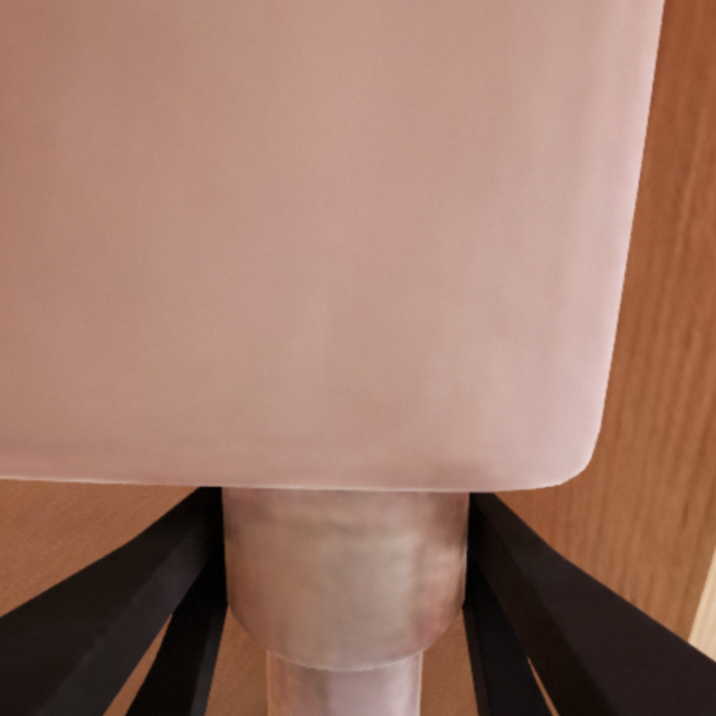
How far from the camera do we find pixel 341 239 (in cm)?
6.7

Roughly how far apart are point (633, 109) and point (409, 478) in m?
0.051

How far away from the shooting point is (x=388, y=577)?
87mm

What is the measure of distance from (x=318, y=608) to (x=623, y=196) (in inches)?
2.84

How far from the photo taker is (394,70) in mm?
62

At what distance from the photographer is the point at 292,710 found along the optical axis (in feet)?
0.344

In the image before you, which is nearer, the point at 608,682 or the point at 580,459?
the point at 608,682

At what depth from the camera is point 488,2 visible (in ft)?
0.197

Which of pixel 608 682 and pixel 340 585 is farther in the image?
pixel 340 585

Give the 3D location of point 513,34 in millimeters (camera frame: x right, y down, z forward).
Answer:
(17, -35, 61)

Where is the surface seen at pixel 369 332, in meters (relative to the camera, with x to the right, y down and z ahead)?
(0.001, -0.003, 0.070)

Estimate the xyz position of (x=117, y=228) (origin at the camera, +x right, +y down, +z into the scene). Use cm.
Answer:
(-3.0, -1.6, 6.9)

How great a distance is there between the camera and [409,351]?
0.070 meters

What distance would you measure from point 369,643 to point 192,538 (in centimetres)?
3.3

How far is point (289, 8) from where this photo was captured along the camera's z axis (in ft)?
0.204

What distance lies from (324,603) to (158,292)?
53 millimetres

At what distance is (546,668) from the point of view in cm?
6.6

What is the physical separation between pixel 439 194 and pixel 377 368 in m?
0.022

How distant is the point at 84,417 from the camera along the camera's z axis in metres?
0.075

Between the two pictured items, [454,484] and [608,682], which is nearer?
[608,682]
